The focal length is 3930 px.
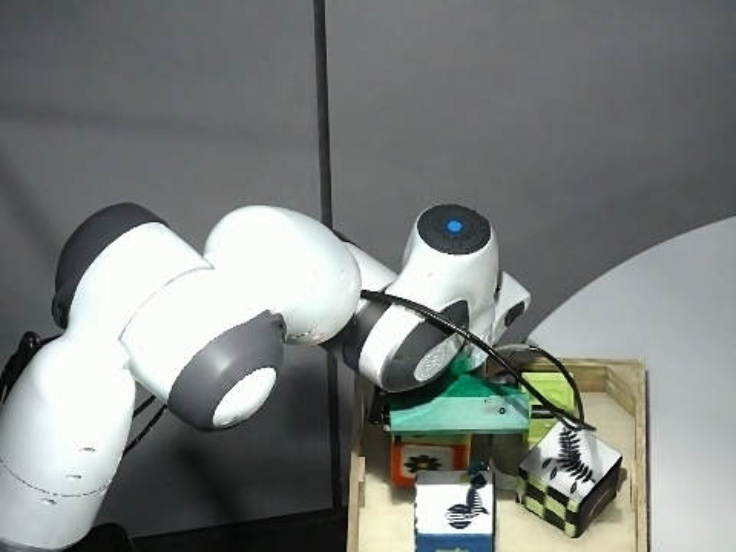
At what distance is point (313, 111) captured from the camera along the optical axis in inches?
168.26

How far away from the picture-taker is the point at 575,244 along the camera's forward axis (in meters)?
4.547

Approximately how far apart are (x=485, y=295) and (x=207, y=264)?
1.457 ft

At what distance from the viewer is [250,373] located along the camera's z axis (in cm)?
325.0

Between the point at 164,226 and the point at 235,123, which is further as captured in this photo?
the point at 235,123

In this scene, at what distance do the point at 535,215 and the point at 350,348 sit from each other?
0.893 meters

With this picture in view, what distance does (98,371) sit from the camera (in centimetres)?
326.0

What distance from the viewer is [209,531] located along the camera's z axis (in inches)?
192.94

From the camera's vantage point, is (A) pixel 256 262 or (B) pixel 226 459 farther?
(B) pixel 226 459

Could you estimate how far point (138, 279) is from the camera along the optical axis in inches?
128.82

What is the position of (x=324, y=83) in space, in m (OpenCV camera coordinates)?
(-0.047, -0.208, 4.242)

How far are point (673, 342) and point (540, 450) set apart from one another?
0.841ft

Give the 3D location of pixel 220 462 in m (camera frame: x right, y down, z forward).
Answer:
(-0.180, 0.227, 4.780)

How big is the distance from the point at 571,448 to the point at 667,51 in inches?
21.34

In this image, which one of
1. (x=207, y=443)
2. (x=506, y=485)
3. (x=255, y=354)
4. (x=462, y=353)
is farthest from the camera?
(x=207, y=443)

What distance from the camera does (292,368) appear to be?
15.256 feet

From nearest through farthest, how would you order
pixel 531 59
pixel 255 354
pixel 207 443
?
pixel 255 354
pixel 531 59
pixel 207 443

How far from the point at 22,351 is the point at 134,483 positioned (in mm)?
1477

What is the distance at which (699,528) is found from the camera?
4.014 meters

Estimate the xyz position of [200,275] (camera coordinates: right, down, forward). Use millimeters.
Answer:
(-140, -1, 3286)

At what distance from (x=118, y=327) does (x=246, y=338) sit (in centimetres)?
10.9

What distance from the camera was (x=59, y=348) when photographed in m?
3.272

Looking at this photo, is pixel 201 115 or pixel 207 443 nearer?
pixel 201 115
